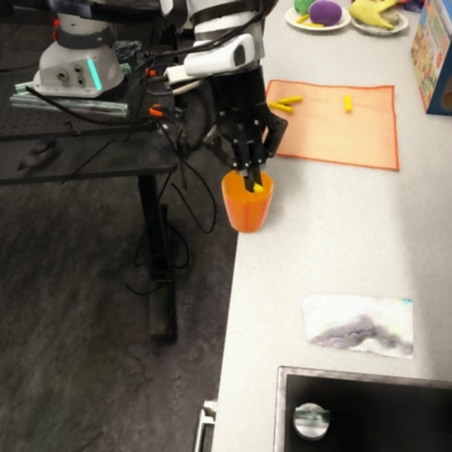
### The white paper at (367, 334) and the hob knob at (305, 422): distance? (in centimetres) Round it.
Approximately 16 cm.

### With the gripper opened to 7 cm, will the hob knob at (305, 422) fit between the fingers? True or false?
true

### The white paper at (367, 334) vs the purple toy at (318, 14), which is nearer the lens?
That's the white paper.

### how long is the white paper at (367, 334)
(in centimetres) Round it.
Roughly 14 cm at its longest.

